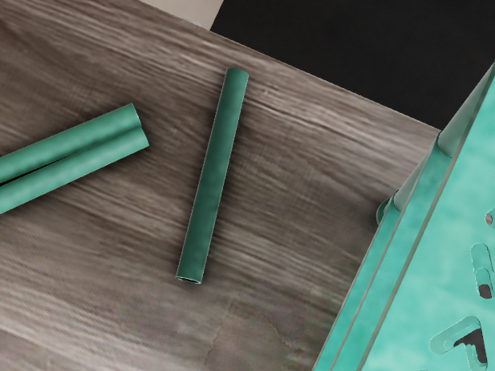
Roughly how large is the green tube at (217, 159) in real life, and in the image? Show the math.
Physical size ≈ 18.2 cm
Opposite edges: (187, 281), (240, 69)
Size in pixels = √((240 − 187)² + (281 − 69)²) = 219 px
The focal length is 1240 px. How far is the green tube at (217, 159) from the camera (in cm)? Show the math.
Distance from the camera = focal length × physical size ÷ size in pixels = 1240 × 18.2 ÷ 219 = 103.1 cm
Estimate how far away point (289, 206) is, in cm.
102.9
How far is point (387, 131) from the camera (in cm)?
104.1
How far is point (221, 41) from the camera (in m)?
1.055
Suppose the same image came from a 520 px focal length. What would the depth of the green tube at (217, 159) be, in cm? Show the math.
Distance from the camera = focal length × physical size ÷ size in pixels = 520 × 18.2 ÷ 219 = 43.2 cm
